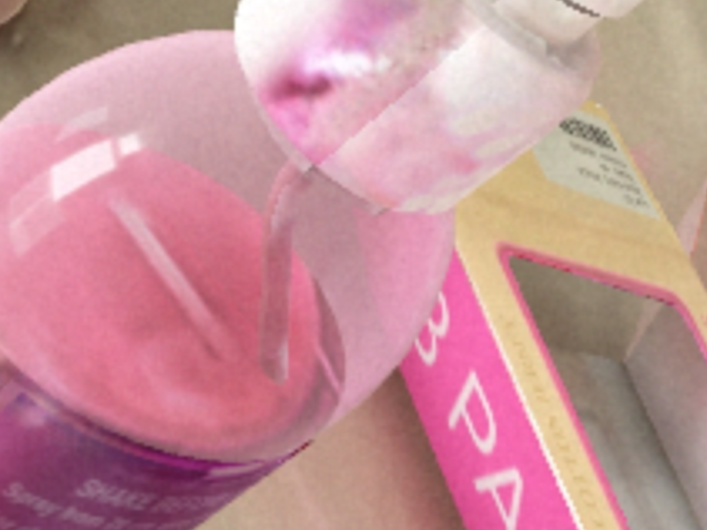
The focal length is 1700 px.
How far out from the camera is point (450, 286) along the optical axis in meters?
0.330

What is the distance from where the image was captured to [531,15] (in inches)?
5.70

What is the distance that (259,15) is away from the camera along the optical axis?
152 mm

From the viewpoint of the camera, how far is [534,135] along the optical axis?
0.153m

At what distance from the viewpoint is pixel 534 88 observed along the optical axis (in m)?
0.146

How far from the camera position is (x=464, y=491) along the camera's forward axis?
342 mm

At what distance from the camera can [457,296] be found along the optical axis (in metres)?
0.328

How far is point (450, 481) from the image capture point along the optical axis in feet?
1.141

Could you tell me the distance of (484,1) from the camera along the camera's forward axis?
0.471 ft
